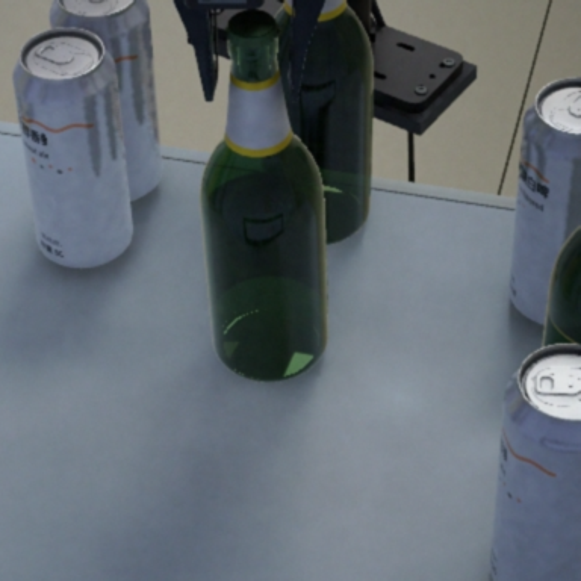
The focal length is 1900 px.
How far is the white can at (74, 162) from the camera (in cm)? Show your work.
True size ≈ 16.6 cm
Opposite edges: (58, 27), (88, 267)
Size in pixels = √((88 − 58)² + (267 − 27)²) = 242 px
Depth = focal length × true size / size in pixels = 1900 × 16.6 / 242 = 130.3 cm
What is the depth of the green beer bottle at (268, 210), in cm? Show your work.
True size ≈ 7.4 cm
Opposite edges: (201, 215), (325, 206)
Size in pixels = √((325 − 201)² + (215 − 206)²) = 124 px
Depth = focal length × true size / size in pixels = 1900 × 7.4 / 124 = 113.4 cm
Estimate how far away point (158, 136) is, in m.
1.33
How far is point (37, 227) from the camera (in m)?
1.29
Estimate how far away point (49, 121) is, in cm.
120.6
